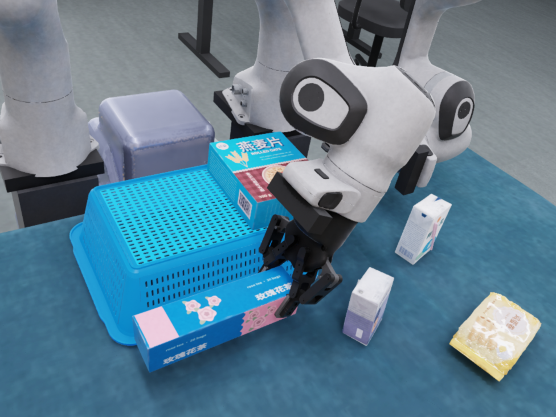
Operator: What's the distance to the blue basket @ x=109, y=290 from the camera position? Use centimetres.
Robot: About 74.0 cm
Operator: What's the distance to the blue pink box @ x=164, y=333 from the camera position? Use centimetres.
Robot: About 60.7 cm
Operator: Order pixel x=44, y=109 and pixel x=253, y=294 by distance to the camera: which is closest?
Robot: Pixel x=253, y=294
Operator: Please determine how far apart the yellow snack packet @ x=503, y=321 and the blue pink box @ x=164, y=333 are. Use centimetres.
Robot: About 51.0 cm
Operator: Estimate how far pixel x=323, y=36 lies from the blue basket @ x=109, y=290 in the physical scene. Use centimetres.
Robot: About 46.4 cm
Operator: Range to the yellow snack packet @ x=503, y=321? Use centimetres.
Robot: About 78.8 cm
